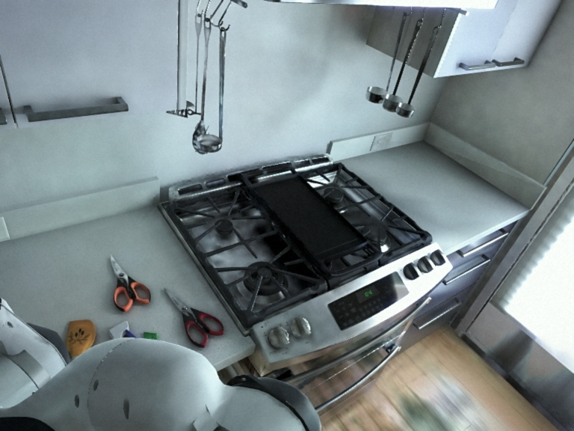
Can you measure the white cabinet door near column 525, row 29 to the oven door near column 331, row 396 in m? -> 1.57
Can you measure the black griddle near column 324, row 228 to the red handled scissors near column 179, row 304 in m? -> 0.52
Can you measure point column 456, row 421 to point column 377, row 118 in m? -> 1.47
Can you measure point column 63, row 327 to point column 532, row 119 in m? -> 1.87
